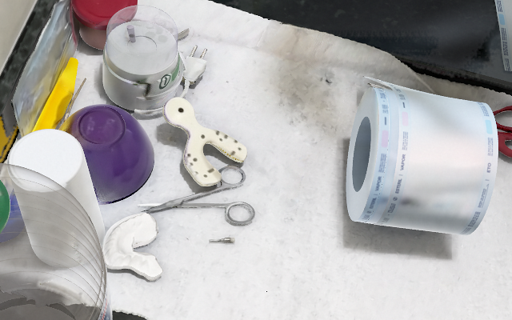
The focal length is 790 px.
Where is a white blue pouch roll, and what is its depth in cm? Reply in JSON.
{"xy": [441, 145], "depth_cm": 72.3}
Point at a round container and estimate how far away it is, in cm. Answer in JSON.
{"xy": [141, 92], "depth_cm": 84.0}
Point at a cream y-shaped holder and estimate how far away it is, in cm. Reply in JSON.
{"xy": [203, 176], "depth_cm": 80.8}
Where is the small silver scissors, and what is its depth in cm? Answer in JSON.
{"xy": [172, 203], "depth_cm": 80.7}
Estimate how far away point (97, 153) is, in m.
0.78
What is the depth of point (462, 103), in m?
0.76
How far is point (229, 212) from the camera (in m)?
0.81
